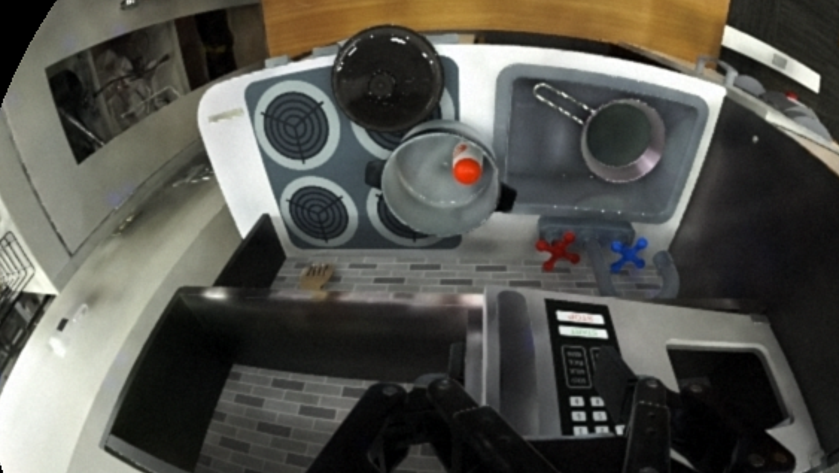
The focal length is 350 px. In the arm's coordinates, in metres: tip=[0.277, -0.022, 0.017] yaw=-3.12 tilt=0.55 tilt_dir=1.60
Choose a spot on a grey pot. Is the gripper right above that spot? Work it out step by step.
Grey pot: at (420, 188)
Going straight down, the gripper lands at: (527, 316)
Error right in the picture ≈ -0.095 m
Error up in the picture ≈ -0.068 m (as if seen from straight overhead; perspective puts the point's pixel above the landing spot)
Picture right, in the arm's axes = (cos(yaw), sin(yaw)) = (cos(-3.12), sin(-3.12)) = (-1.000, -0.022)
Picture up, in the arm's axes = (-sin(yaw), cos(yaw)) = (0.022, -1.000)
Move = error right · picture right + error up · picture up = -0.095 · (-1.000, -0.022) + (-0.068) · (0.022, -1.000) = (0.094, 0.070) m
Target = tip + move = (0.277, -0.022) + (0.094, 0.070) = (0.371, 0.048) m
Length of the move = √(0.094² + 0.070²) = 0.117 m
Lined up (within 0.02 m)? 0.117 ≥ 0.02, so no
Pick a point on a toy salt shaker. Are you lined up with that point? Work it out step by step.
Toy salt shaker: at (471, 164)
Going straight down, the gripper lands at: (527, 316)
Error right in the picture ≈ -0.035 m
Error up in the picture ≈ -0.007 m (as if seen from straight overhead; perspective puts the point's pixel above the landing spot)
Picture right, in the arm's axes = (cos(yaw), sin(yaw)) = (cos(-3.12), sin(-3.12)) = (-1.000, -0.022)
Picture up, in the arm's axes = (-sin(yaw), cos(yaw)) = (0.022, -1.000)
Move = error right · picture right + error up · picture up = -0.035 · (-1.000, -0.022) + (-0.007) · (0.022, -1.000) = (0.035, 0.008) m
Target = tip + move = (0.277, -0.022) + (0.035, 0.008) = (0.312, -0.014) m
Length of the move = √(0.035² + 0.008²) = 0.036 m
Lined up (within 0.02 m)? 0.036 ≥ 0.02, so no
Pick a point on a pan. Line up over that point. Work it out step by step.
Pan: at (608, 148)
Going straight down, the gripper lands at: (527, 316)
Error right in the picture ≈ 0.153 m
Error up in the picture ≈ -0.023 m (as if seen from straight overhead; perspective puts the point's pixel above the landing spot)
Picture right, in the arm's axes = (cos(yaw), sin(yaw)) = (cos(-3.12), sin(-3.12)) = (-1.000, -0.022)
Picture up, in the arm's axes = (-sin(yaw), cos(yaw)) = (0.022, -1.000)
Move = error right · picture right + error up · picture up = 0.153 · (-1.000, -0.022) + (-0.023) · (0.022, -1.000) = (-0.154, 0.020) m
Target = tip + move = (0.277, -0.022) + (-0.154, 0.020) = (0.123, -0.002) m
Length of the move = √((-0.154)² + 0.020²) = 0.155 m
Lined up already (within 0.02 m)? 0.155 ≥ 0.02, so no
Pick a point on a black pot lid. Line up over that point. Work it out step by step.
Black pot lid: at (380, 75)
Going straight down, the gripper lands at: (527, 316)
Error right in the picture ≈ -0.127 m
Error up in the picture ≈ 0.079 m
Picture right, in the arm's axes = (cos(yaw), sin(yaw)) = (cos(-3.12), sin(-3.12)) = (-1.000, -0.022)
Picture up, in the arm's axes = (-sin(yaw), cos(yaw)) = (0.022, -1.000)
Move = error right · picture right + error up · picture up = -0.127 · (-1.000, -0.022) + 0.079 · (0.022, -1.000) = (0.129, -0.076) m
Target = tip + move = (0.277, -0.022) + (0.129, -0.076) = (0.406, -0.098) m
Length of the move = √(0.129² + (-0.076)²) = 0.150 m
Lined up already (within 0.02 m)? 0.150 ≥ 0.02, so no
